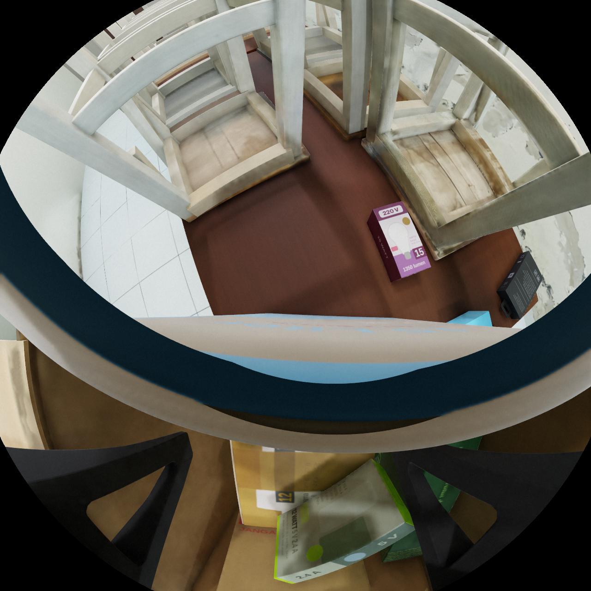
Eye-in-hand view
- How far is pixel (391,491) displaced sideways from the gripper fingers?
1) 6.8 cm right 2) 6.8 cm left
- 1
- How far is pixel (495,442) displaced sideways from the gripper fingers?
1) 15.0 cm left 2) 15.0 cm right
- 2
- How far is pixel (125,412) displaced sideways from the gripper fingers?
1) 9.9 cm left 2) 9.9 cm right
- 1
- Would moving the gripper 4 cm in its pointing direction leave it still before pixel (495,442)?
1) Yes 2) No
- 2
- If the hand keeps moving straight where it points, how far until the fingertips are level with pixel (125,412)?
- 1.7 cm.
- How much does the wrist need to advance for the fingertips to be even with pixel (391,491)?
1) 2.5 cm 2) 1.3 cm
- 1
